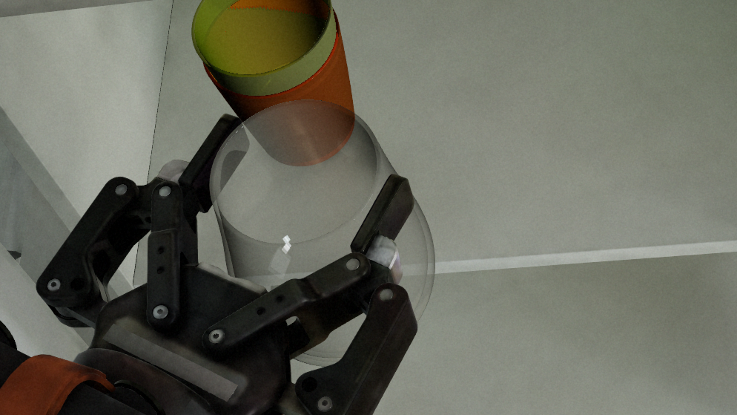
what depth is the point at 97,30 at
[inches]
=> Close to 32.0 in.
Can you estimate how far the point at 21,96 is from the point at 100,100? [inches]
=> I'd say 3.9 in.
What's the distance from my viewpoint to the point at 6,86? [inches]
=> About 27.4 in.
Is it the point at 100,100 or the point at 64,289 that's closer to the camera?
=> The point at 64,289, I think.
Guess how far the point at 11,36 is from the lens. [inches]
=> Depth: 27.8 in.
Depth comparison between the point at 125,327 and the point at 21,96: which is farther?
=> The point at 21,96, I'd say.
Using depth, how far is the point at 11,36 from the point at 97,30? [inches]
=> Estimated: 4.4 in.
